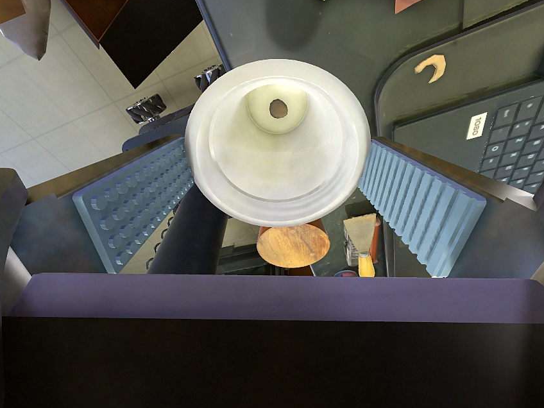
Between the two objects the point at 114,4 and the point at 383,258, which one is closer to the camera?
the point at 383,258

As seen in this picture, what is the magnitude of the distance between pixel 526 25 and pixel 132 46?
2.405ft

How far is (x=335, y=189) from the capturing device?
0.112m

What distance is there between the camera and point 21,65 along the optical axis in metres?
0.891

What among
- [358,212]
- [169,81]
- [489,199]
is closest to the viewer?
[489,199]

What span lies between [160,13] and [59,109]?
32.28 inches

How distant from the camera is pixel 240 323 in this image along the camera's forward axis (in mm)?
18

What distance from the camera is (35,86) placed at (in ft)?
3.079

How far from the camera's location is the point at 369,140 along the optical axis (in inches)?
3.52

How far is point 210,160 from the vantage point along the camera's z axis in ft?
0.360

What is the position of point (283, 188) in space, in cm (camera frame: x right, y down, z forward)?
(0.7, -0.9, 13.3)

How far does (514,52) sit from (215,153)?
0.286 metres

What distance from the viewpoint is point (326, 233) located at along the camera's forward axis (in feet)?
0.822

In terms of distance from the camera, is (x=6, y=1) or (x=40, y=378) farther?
(x=6, y=1)

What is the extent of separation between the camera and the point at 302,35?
0.695 feet

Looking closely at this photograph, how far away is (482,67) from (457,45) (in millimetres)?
37

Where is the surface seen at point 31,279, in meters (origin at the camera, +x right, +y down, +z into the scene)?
(-0.025, 0.008, 0.023)
